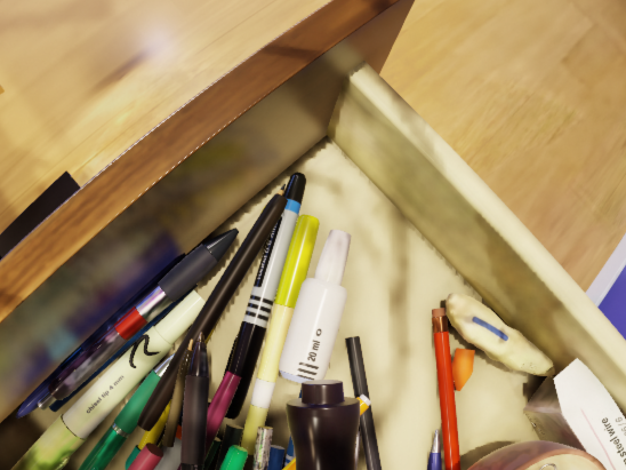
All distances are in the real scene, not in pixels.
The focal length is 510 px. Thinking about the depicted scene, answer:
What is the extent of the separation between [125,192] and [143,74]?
1281 mm

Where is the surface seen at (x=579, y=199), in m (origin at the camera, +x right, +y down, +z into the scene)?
(0.801, -0.093, 1.373)

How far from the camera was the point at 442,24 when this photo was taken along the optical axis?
1.432m

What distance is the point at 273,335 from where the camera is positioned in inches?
9.88

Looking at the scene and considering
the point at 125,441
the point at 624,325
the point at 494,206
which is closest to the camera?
the point at 494,206

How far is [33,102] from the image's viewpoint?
1.246 metres

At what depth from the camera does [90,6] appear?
131.7cm

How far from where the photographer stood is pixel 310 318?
9.54 inches

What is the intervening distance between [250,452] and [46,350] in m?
0.110

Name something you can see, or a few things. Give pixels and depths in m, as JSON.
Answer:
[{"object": "rose felt pen", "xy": [145, 468], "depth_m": 0.219}, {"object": "yellow highlighter", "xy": [286, 300], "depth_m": 0.254}]

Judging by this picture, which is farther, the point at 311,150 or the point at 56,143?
the point at 56,143

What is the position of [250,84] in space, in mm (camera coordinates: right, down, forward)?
(-22, -52, 170)

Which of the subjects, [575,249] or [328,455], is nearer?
[328,455]

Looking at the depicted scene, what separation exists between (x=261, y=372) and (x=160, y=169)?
12.8 cm

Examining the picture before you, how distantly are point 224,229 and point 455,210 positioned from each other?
0.121 meters

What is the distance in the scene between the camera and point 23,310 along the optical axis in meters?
0.153

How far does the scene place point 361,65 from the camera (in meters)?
0.219

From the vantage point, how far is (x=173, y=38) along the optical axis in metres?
1.325
